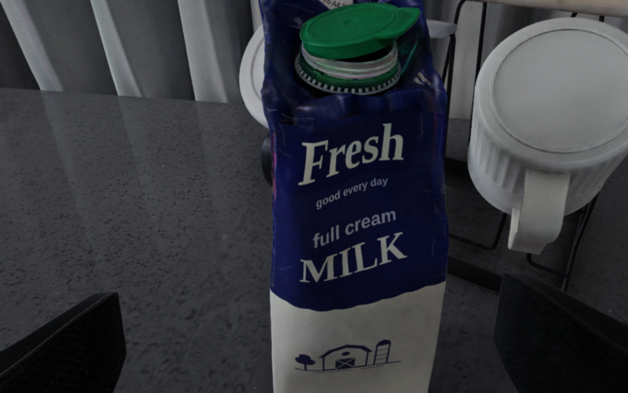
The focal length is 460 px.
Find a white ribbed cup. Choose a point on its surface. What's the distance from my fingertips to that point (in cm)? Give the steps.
Where the fingertips would meet: pixel (308, 321), depth ≈ 11.7 cm
White ribbed cup: pixel (547, 86), depth ≈ 20.9 cm
Forward = object depth - fingertip depth = 20.9 - 11.7 = 9.2 cm
Right of the fingertips ≈ 10.7 cm
Down from the fingertips ≈ -8.2 cm
Total distance = √(forward² + right² + down²) = √(9.2² + 10.7² + (-8.2)²) = 16.3 cm
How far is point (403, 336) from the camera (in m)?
0.185
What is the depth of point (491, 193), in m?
0.280
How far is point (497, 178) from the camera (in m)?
0.251
